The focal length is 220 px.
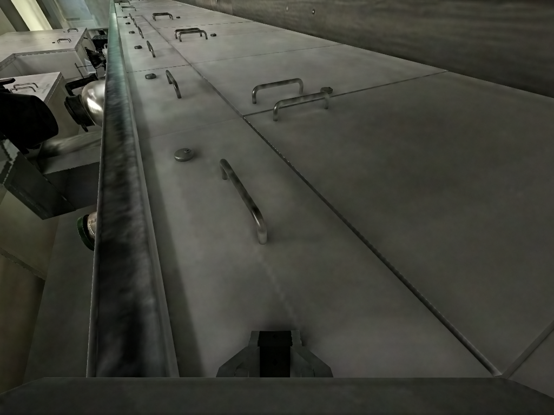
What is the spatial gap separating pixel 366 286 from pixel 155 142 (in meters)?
0.323

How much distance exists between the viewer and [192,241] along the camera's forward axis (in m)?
0.194

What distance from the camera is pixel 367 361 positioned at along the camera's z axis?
0.132 meters

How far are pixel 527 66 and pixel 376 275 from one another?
2.339 feet

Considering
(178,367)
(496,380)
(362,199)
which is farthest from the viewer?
(362,199)

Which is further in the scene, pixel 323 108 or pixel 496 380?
pixel 323 108

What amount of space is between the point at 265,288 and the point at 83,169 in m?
0.961

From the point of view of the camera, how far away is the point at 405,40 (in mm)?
715

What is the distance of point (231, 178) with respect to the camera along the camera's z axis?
0.209m

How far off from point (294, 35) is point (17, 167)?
1109mm

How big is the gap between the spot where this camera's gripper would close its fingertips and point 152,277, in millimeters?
100

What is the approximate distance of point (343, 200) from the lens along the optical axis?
228 millimetres

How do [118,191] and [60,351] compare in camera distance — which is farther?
[60,351]

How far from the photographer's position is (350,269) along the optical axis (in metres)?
0.174

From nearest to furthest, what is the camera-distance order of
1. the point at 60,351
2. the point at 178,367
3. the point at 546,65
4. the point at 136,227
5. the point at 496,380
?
1. the point at 496,380
2. the point at 178,367
3. the point at 136,227
4. the point at 546,65
5. the point at 60,351

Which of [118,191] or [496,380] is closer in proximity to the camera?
[496,380]

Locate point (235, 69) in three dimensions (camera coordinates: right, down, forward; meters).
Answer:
(-0.108, -0.361, 0.572)

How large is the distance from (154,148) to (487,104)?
57.5 centimetres

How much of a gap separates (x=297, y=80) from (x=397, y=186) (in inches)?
11.61

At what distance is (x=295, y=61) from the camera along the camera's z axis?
24.53 inches

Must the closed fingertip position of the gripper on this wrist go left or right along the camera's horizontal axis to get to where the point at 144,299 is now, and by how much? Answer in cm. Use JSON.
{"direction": "left", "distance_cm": 9.0}

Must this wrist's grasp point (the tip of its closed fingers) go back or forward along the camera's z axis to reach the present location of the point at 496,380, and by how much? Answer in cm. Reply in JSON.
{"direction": "back", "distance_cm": 5.2}

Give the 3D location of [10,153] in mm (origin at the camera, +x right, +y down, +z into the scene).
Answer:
(-820, -166, 675)

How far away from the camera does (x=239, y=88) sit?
46.6cm

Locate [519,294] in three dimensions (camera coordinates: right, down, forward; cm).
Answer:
(17.4, 6.3, 15.8)

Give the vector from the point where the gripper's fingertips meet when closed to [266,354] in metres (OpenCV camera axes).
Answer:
(-0.005, -0.004, -0.019)

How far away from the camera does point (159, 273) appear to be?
0.589 feet
